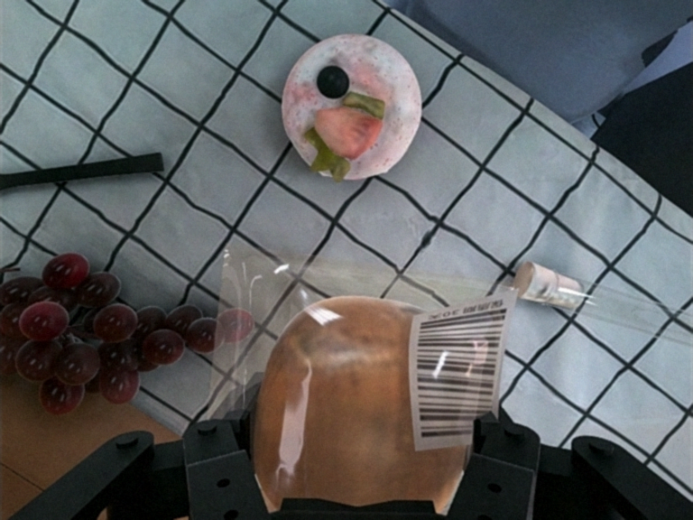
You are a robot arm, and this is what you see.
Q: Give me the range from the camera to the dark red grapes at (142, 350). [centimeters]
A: 20.9cm
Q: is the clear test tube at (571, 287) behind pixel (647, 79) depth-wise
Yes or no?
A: no
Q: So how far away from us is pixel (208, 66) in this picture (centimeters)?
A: 21.7cm
